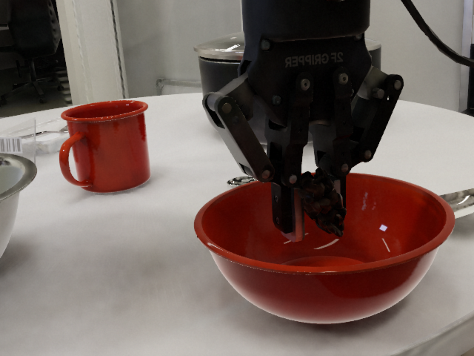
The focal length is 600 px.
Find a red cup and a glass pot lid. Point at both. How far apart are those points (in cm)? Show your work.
Red cup: pixel (122, 166), depth ~ 62.3 cm
Glass pot lid: pixel (236, 50), depth ~ 71.4 cm
Difference across the image ~ 18.2 cm
Depth difference = 71.4 - 62.3 = 9.1 cm
Straight-line distance = sqrt(difference across the image**2 + depth difference**2) = sqrt(18.2**2 + 9.1**2) = 20.3 cm
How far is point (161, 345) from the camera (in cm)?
36.0
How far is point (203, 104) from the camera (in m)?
0.353
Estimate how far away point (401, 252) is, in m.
0.417
